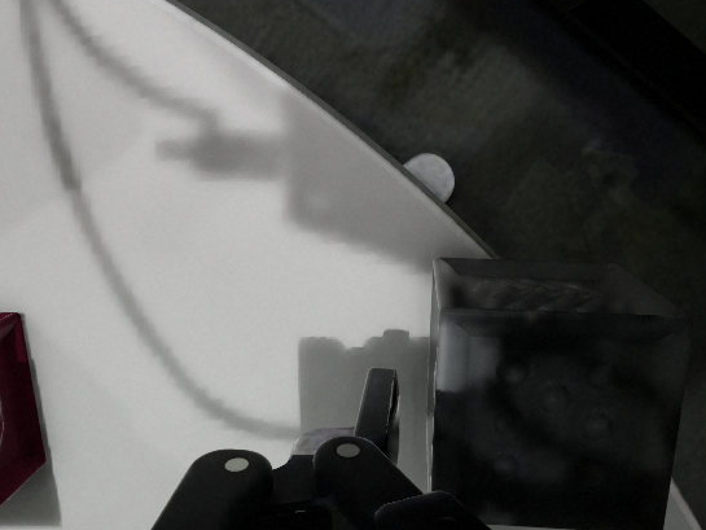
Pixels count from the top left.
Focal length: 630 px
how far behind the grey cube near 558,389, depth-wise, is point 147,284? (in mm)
around 59 mm

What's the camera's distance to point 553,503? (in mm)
around 150 mm

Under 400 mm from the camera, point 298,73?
no

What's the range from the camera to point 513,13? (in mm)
around 855 mm

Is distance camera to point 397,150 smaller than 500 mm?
no

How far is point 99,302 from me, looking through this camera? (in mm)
around 205 mm

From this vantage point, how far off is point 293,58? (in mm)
around 897 mm

